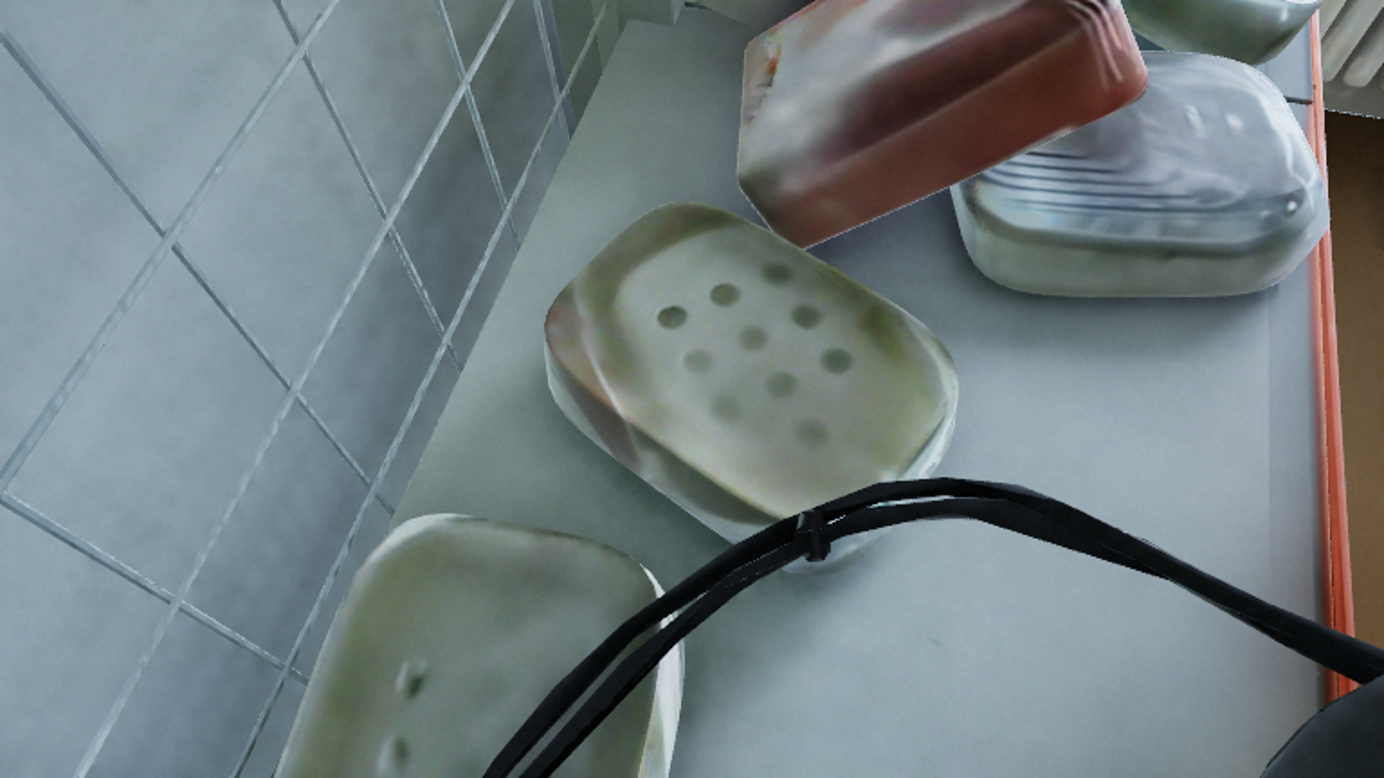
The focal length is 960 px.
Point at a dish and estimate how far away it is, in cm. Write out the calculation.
Pixel: (698, 366)
Endpoints: (666, 494), (830, 264)
Apparent span = √((830 − 666)² + (494 − 264)²) = 282 px
Physical span ≈ 9.1 cm
Depth = focal length × physical span / apparent span = 960 × 9.1 / 282 = 31.0 cm
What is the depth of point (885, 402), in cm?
28.9
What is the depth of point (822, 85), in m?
0.336
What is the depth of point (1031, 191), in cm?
33.8
